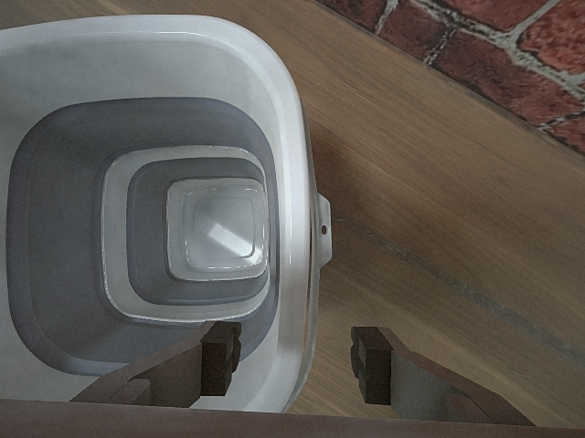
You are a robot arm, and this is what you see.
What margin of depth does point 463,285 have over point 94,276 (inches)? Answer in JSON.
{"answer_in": 4.0}
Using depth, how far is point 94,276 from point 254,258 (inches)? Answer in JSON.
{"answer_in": 6.8}
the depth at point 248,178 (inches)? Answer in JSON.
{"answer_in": 10.5}
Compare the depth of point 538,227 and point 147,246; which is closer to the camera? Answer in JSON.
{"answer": "point 147,246"}
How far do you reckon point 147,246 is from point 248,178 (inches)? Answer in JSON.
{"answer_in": 6.1}
